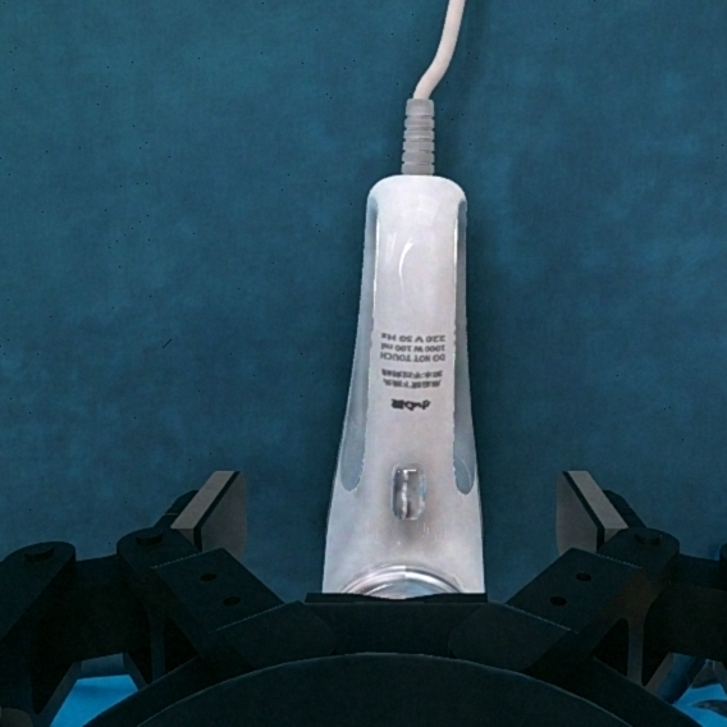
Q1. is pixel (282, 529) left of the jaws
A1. Yes.

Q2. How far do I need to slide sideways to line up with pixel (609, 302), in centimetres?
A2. 9 centimetres to the right.

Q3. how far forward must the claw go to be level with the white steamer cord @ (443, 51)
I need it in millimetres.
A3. 99 millimetres.

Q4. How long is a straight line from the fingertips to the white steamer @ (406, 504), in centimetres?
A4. 5 centimetres.

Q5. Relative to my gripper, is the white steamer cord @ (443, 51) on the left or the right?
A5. Right.

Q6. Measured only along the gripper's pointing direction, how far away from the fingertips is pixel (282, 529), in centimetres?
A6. 14 centimetres.

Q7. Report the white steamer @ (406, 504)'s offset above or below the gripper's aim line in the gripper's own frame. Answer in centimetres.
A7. 2 centimetres down.

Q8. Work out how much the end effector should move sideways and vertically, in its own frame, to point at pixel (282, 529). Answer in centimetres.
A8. 6 centimetres to the left; 7 centimetres down.

